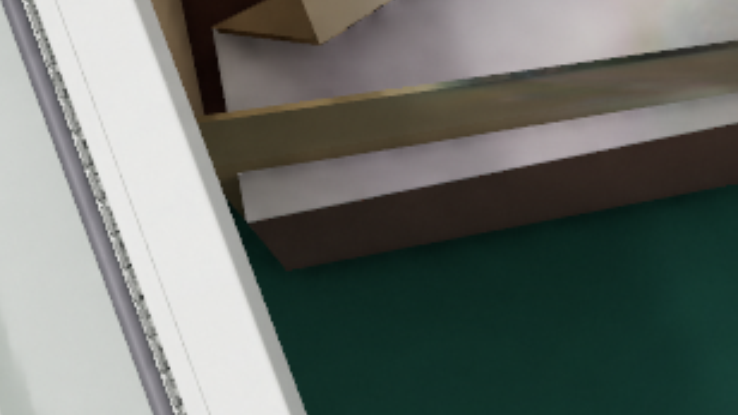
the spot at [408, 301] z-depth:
2.46 metres.
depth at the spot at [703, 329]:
2.44 metres.
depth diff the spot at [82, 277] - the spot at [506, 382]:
-0.55 metres.
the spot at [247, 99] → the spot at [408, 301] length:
0.25 metres.
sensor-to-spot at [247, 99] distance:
2.27 metres.
